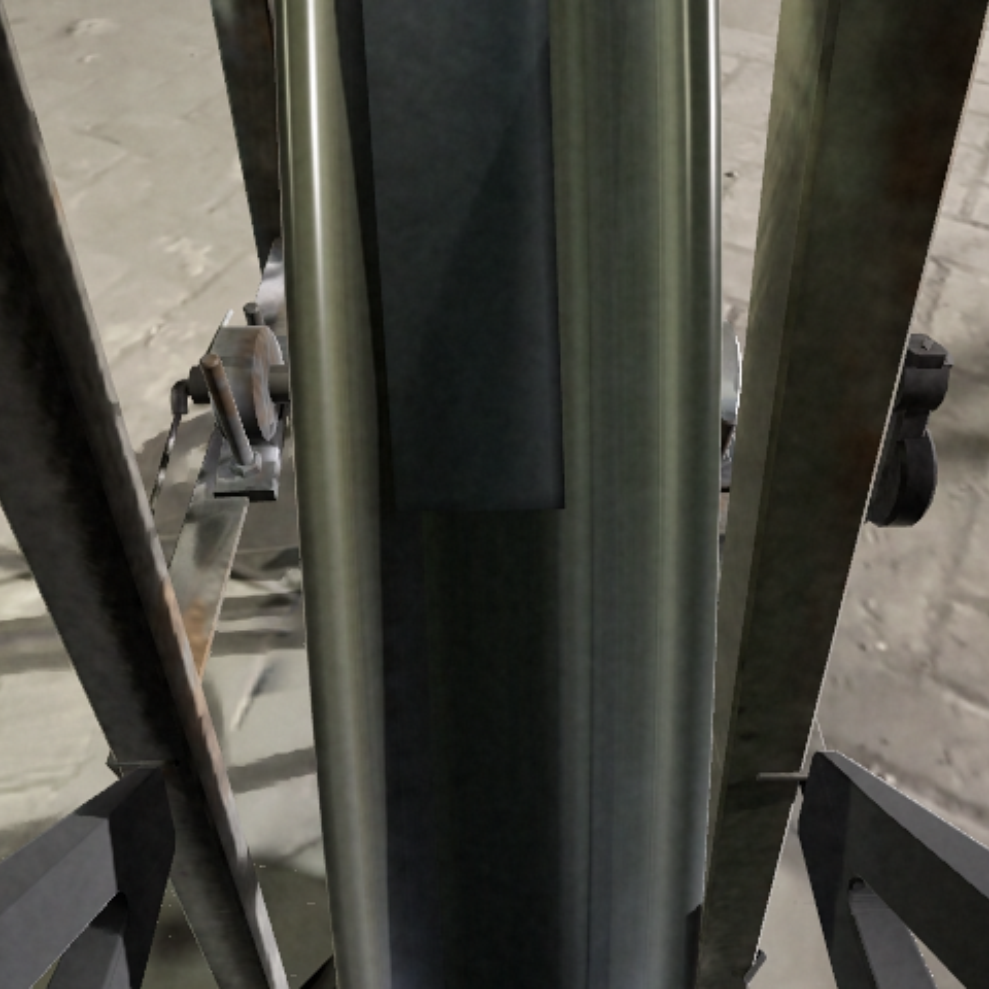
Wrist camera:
end effector to point (11,373) axial: 9.4 centimeters.
forward reach from fingertips to point (771,299): 9.7 centimeters.
range to point (837,139) from gripper tips: 12.4 centimeters.
Cam view up-or-down from the gripper's centerline for point (771,299): Up.
gripper line-up move for point (11,373): Left 10.3 centimeters, then up 2.8 centimeters.
hand lateral shift for point (771,299): Right 6.1 centimeters.
